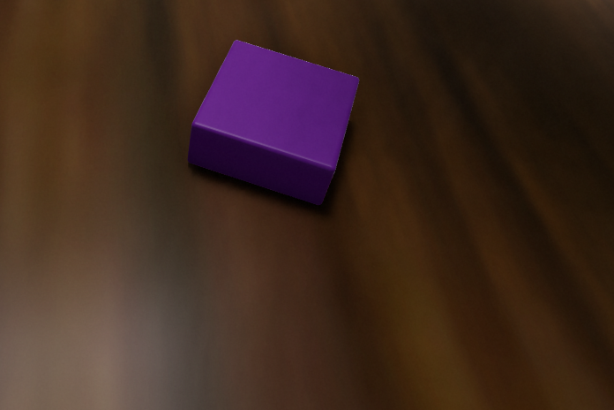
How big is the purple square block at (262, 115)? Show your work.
Real span: about 2.7 cm
Endpoints: (204, 97), (343, 142)
Span in pixels = sqrt((343 - 204)^2 + (142 - 97)^2) = 146 px
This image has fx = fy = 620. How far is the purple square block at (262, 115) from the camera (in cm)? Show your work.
Depth = focal length * real span / span in pixels = 620 * 2.7 / 146 = 11.5 cm
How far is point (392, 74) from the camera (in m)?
0.147
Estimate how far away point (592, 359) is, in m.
0.106
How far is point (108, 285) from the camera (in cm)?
10.2
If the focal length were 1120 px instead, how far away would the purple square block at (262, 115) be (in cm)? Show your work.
Depth = focal length * real span / span in pixels = 1120 * 2.7 / 146 = 20.7 cm
